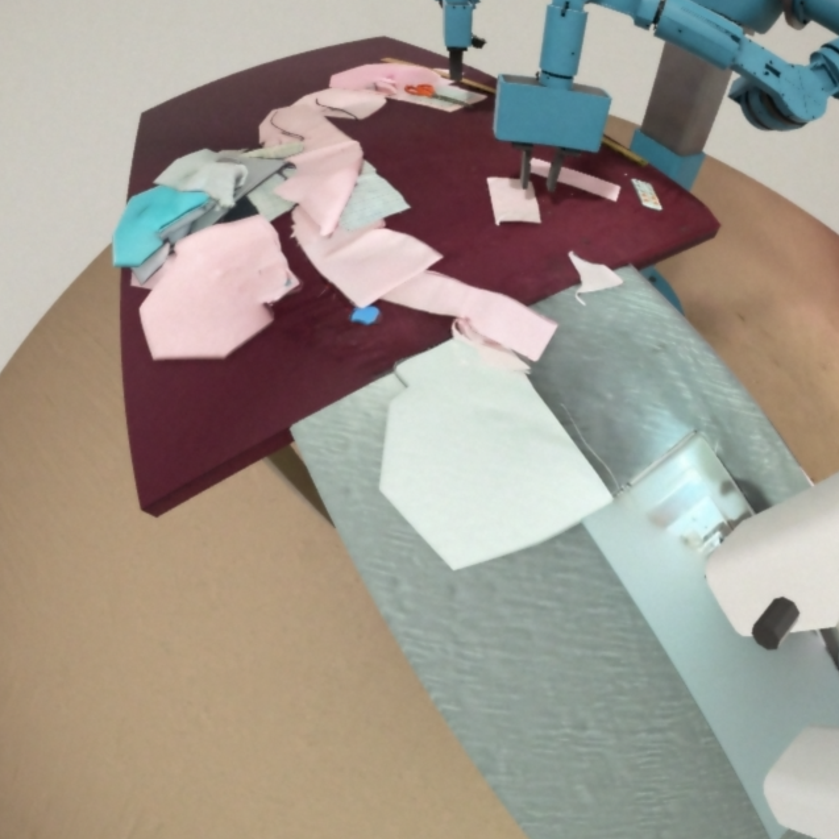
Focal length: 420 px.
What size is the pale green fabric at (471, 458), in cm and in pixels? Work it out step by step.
True span ≈ 21.9 cm
Edges: (400, 359), (533, 545)
Span in the image = sqrt((533 - 400)^2 + (545 - 359)^2) = 229 px
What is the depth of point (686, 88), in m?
0.55
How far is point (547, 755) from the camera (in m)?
0.26
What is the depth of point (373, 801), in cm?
80.1
